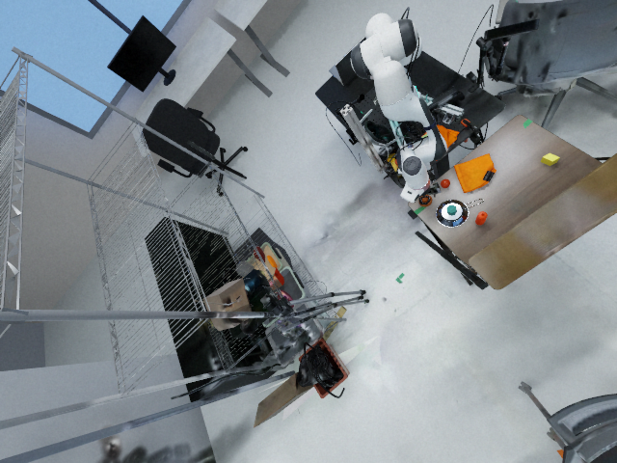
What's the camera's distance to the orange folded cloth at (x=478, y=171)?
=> approximately 4 ft
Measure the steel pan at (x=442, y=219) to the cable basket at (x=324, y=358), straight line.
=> approximately 4 ft
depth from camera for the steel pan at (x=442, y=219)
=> approximately 4 ft
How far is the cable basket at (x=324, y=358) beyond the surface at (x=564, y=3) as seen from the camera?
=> approximately 3 ft
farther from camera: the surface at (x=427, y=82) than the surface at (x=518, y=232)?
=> yes
